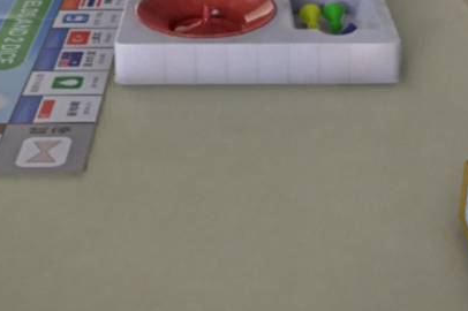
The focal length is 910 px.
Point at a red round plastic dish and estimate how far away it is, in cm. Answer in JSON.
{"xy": [173, 12], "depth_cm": 68.0}
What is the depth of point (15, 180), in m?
0.509
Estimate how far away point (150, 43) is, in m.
0.608
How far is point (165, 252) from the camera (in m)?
0.453
